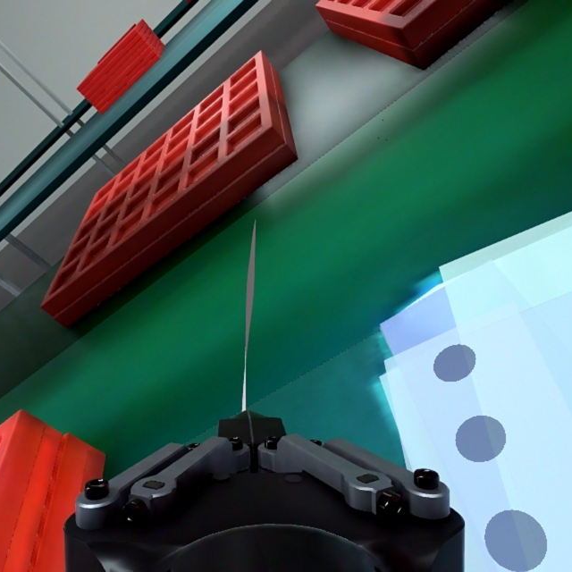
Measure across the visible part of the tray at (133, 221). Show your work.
True size ≈ 47.9 cm
Opposite edges: (47, 291), (275, 93)
Size in pixels = √((275 − 47)² + (291 − 93)²) = 302 px
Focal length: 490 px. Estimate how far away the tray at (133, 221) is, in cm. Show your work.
Depth = focal length × true size / size in pixels = 490 × 47.9 / 302 = 77.7 cm
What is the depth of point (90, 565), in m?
0.104
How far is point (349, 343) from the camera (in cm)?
36.2
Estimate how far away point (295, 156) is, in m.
0.624
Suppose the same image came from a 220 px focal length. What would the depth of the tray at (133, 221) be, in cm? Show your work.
Depth = focal length × true size / size in pixels = 220 × 47.9 / 302 = 34.9 cm
